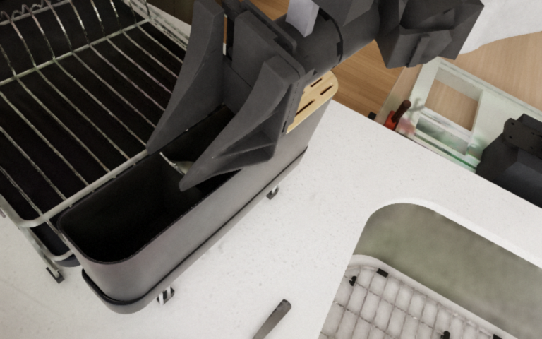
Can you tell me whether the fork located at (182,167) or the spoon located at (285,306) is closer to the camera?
fork

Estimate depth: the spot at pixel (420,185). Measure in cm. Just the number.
60.7

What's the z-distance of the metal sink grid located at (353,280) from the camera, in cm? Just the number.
72.8

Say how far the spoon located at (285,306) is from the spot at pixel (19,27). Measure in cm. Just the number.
53.8

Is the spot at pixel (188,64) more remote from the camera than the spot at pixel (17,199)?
No.

